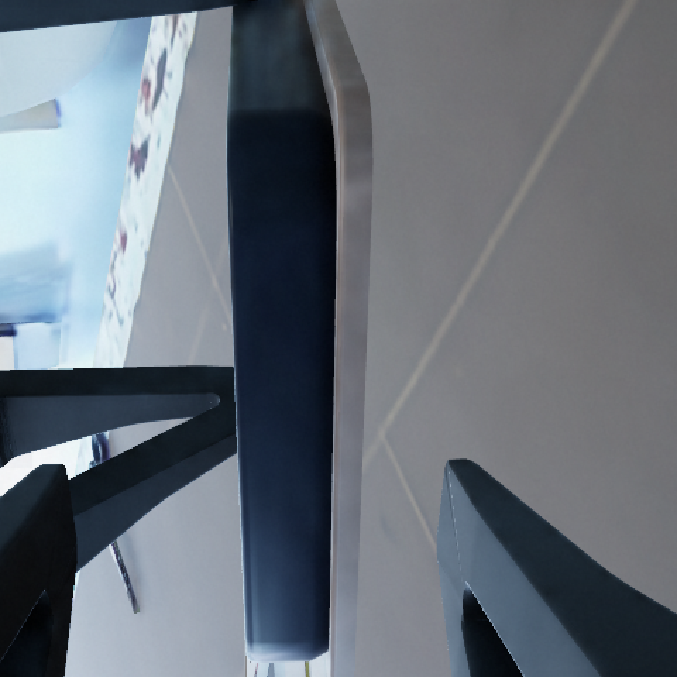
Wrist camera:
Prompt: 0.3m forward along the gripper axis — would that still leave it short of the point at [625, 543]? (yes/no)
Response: no

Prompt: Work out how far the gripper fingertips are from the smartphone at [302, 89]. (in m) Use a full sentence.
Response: From the fingertips, the distance to the smartphone at [302, 89] comes to 0.048m.

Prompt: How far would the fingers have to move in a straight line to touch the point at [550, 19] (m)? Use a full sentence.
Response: The point at [550, 19] is located 0.367m from the end effector's fingertips.

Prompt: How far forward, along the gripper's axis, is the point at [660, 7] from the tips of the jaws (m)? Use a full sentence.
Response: Along the tool axis, the point at [660, 7] sits beyond the tool tip by 0.288m.

